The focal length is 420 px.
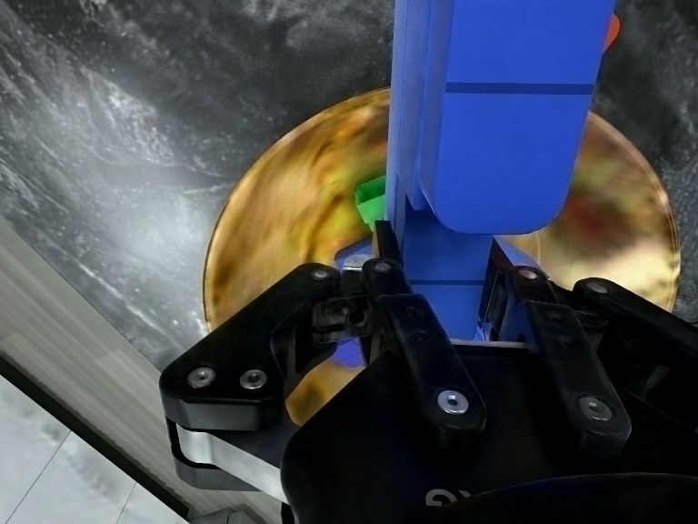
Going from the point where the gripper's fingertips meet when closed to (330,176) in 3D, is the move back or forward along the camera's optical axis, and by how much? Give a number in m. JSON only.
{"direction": "forward", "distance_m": 0.160}

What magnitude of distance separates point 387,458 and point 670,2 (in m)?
0.377

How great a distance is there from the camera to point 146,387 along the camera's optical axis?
1816mm

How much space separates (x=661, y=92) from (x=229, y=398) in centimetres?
38.9

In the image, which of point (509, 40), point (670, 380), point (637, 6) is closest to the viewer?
point (509, 40)

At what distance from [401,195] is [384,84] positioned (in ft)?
0.705

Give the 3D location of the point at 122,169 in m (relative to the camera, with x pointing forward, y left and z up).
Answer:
(0.357, 0.192, 0.078)

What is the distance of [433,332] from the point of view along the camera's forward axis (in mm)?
91

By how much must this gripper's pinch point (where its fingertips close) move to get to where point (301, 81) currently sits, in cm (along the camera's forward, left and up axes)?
(15.0, 6.8, 13.1)

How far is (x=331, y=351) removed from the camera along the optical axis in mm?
127

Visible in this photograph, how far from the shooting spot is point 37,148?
350 millimetres

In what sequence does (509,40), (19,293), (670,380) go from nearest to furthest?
(509,40)
(670,380)
(19,293)

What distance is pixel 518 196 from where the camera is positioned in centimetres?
9.0

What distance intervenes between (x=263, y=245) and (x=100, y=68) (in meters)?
0.179

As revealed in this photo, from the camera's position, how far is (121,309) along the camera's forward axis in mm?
428

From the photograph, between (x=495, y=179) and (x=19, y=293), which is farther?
(x=19, y=293)

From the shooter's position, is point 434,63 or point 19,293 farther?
point 19,293

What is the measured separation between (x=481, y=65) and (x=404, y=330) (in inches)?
2.14

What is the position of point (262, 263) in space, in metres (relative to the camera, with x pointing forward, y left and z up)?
(0.347, 0.071, -0.001)

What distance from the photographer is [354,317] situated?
0.126m

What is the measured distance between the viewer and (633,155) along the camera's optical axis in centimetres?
25.4

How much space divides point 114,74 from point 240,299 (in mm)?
197

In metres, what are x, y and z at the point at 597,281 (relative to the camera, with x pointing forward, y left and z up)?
(0.124, -0.073, -0.006)

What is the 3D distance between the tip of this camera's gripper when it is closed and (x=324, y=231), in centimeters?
21.0

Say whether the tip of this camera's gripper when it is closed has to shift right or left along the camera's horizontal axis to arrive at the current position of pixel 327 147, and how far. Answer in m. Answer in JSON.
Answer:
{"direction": "left", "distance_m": 0.046}

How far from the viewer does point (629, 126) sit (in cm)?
33.4

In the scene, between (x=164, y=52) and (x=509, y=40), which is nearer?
(x=509, y=40)
